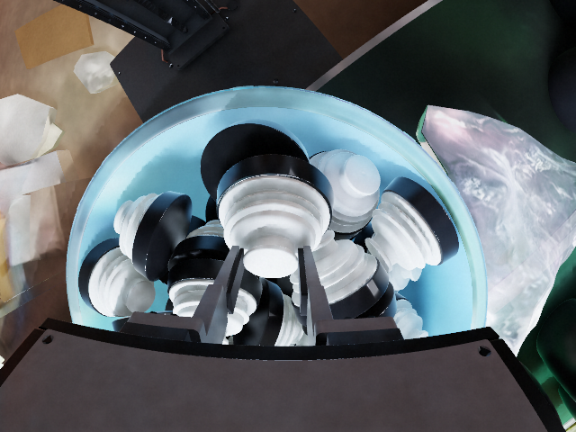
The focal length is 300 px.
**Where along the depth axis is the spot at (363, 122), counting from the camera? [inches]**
7.3 inches or so.

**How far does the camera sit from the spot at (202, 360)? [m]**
The camera is 0.069 meters from the spot at (202, 360).

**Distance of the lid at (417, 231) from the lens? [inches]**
Roughly 7.4 inches.

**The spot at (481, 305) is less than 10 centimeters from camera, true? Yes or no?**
No

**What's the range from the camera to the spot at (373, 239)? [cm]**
The camera is 21.5 centimeters from the spot at (373, 239).

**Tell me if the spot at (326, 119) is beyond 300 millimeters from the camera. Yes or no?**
No

